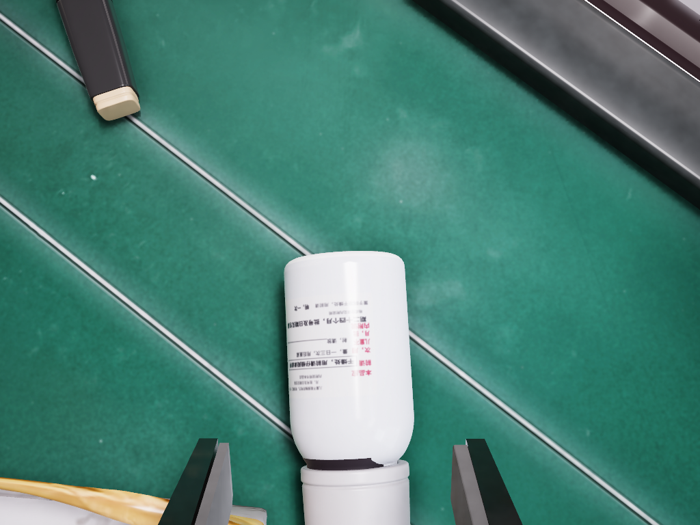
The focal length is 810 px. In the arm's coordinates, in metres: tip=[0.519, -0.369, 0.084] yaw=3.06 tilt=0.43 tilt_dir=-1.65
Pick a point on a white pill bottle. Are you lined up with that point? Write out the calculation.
White pill bottle: pixel (341, 411)
Where the gripper would land: (343, 455)
Gap right in the picture ≈ -0.001 m
Gap up in the picture ≈ 0.012 m
Picture right, in the arm's axes = (cos(yaw), sin(yaw)) = (cos(3.06), sin(3.06)) = (-0.997, 0.082)
Picture up, in the arm's axes = (-sin(yaw), cos(yaw)) = (-0.082, -0.997)
Move = gap right · picture right + gap up · picture up = -0.001 · (-0.997, 0.082) + 0.012 · (-0.082, -0.997) = (0.000, -0.012) m
New position = tip + move = (0.519, -0.369) + (0.000, -0.012) = (0.519, -0.381) m
Length of the move = √(0.000² + (-0.012)²) = 0.012 m
Lined up (within 0.02 m)? 0.012 < 0.02, so yes
